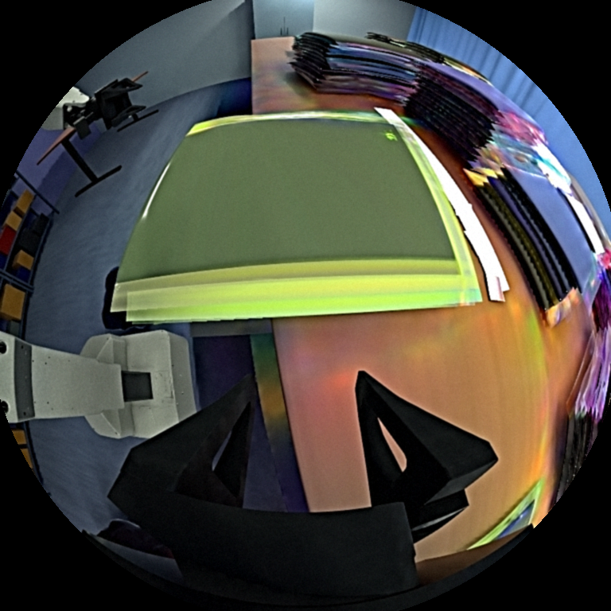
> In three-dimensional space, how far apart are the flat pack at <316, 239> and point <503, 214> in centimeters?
36.3
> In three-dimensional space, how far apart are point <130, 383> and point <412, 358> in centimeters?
93.9
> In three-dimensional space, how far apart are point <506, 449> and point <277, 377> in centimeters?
43.9
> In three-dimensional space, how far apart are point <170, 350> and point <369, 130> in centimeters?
100.5
